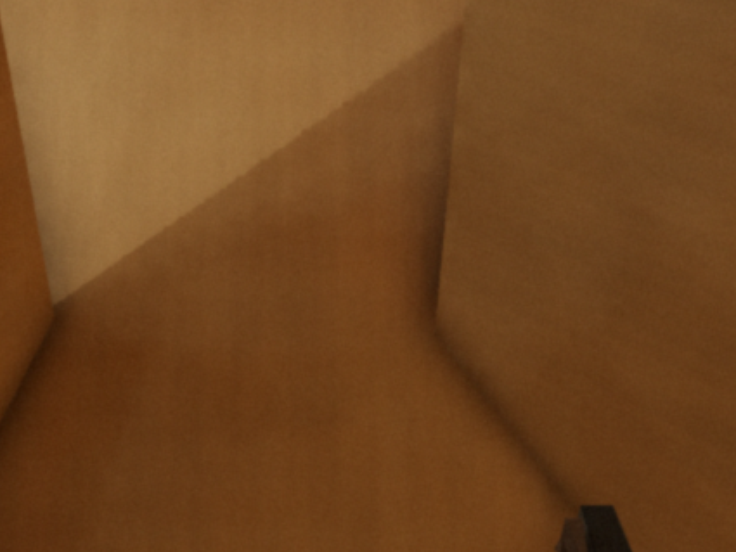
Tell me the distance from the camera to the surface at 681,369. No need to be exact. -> 15 cm.
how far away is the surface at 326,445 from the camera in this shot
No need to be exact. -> 18 cm.
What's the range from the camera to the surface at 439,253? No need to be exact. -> 19 cm.
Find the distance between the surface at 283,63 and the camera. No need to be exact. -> 20 cm.
